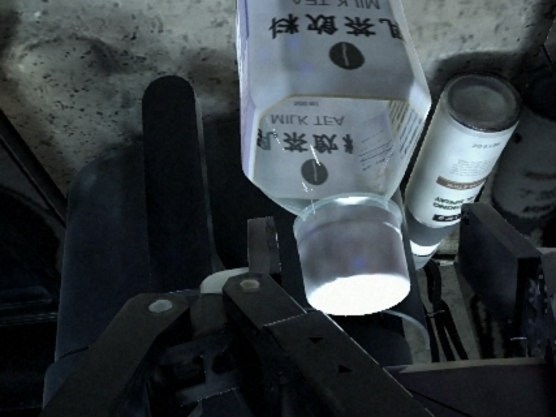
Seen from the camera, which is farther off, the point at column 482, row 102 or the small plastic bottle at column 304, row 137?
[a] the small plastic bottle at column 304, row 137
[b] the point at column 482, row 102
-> b
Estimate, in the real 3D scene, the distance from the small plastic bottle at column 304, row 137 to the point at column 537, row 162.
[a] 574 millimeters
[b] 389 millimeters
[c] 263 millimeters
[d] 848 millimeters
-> c
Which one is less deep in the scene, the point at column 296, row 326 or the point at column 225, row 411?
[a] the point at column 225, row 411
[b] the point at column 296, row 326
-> b
